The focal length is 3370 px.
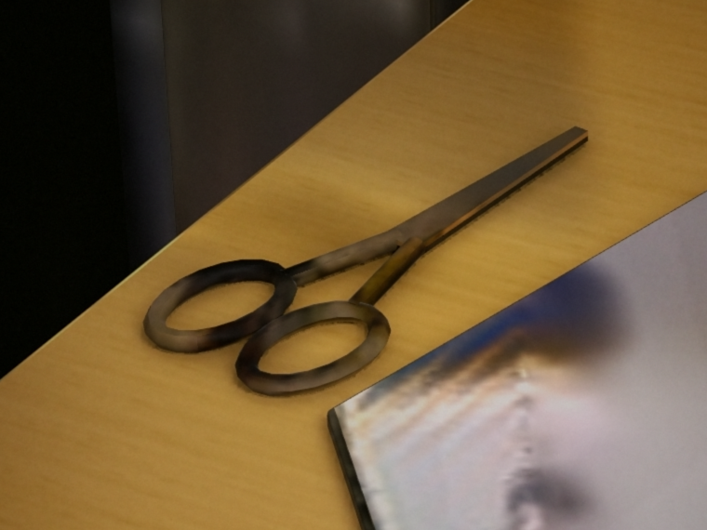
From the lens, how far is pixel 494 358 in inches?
44.43

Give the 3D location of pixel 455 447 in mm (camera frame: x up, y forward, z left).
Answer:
(-59, 1083, -33)

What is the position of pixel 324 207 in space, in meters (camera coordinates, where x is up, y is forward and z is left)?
(0.021, 1.235, 0.011)

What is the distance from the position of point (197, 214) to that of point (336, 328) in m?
0.450

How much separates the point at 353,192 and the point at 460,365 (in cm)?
13.9

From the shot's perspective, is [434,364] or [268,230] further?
[268,230]

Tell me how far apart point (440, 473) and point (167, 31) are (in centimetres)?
53.3

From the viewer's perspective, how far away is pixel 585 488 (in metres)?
1.061

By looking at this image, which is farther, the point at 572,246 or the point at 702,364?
the point at 572,246

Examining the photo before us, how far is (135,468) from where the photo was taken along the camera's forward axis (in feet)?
3.582

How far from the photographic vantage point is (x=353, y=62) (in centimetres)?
151.2

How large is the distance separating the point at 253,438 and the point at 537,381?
0.315ft

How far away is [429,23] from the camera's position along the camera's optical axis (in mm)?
1479

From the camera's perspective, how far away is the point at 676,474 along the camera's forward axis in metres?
1.066

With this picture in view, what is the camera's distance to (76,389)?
1.134 meters

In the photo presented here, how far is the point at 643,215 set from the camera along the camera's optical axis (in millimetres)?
1223
